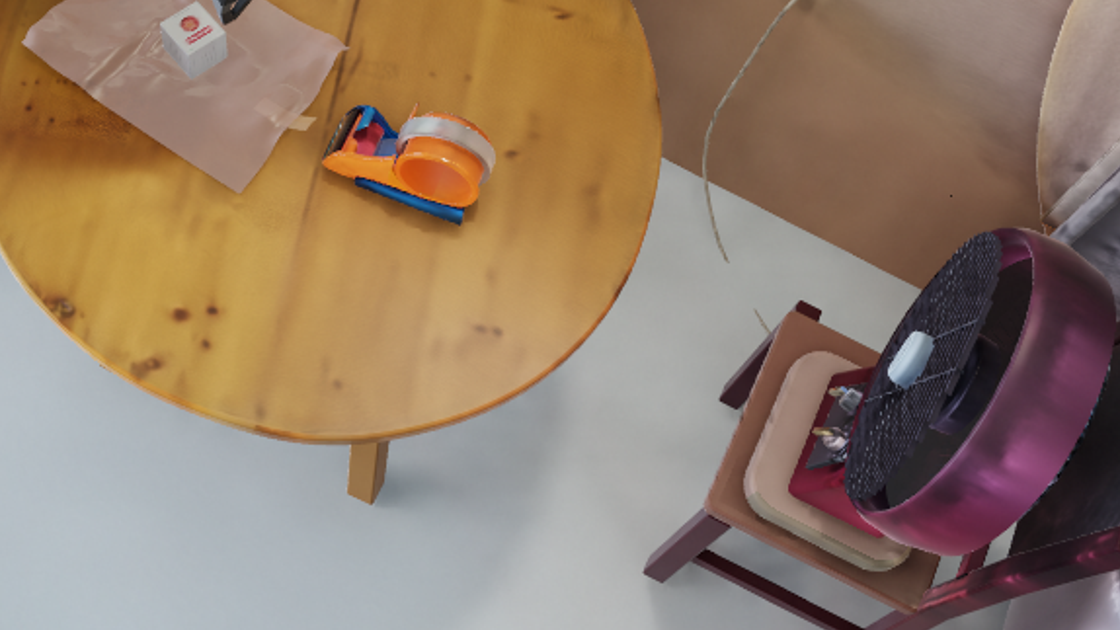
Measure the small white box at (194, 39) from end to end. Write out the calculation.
Real span ≈ 6.0 cm
Edge pixels: (173, 15), (215, 64)
Apparent span = √((215 − 173)² + (64 − 15)²) = 65 px
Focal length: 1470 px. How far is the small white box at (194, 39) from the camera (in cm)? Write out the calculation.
Distance from the camera = focal length × real span / apparent span = 1470 × 6.0 / 65 = 135.7 cm
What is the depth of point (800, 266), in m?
2.056
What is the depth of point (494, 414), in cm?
190.3
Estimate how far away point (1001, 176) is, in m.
1.831
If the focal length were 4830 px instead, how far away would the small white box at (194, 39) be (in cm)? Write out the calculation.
Distance from the camera = focal length × real span / apparent span = 4830 × 6.0 / 65 = 445.8 cm
